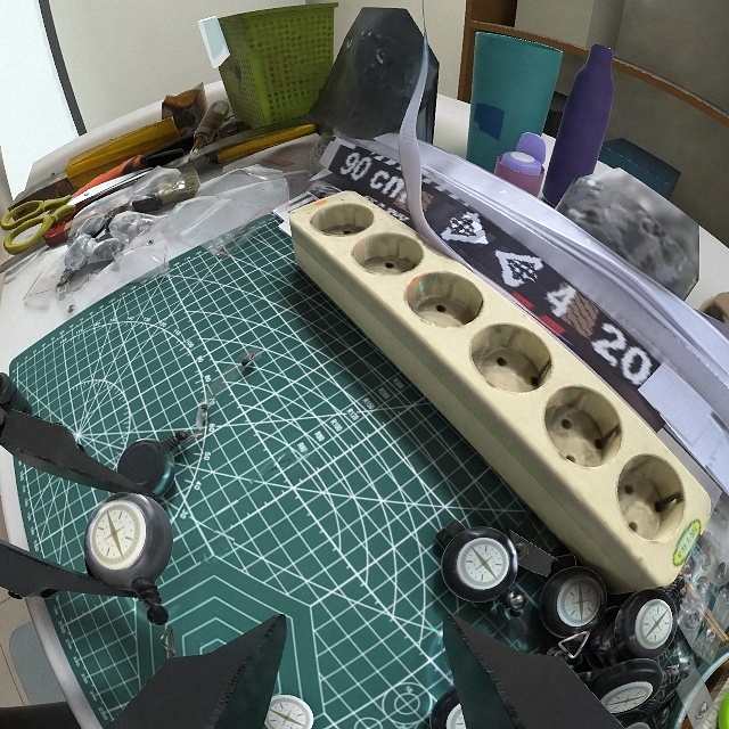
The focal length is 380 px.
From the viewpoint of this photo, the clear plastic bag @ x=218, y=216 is 28 cm away.
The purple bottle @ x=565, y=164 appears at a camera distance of 28 cm.
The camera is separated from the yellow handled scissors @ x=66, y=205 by 32 cm.
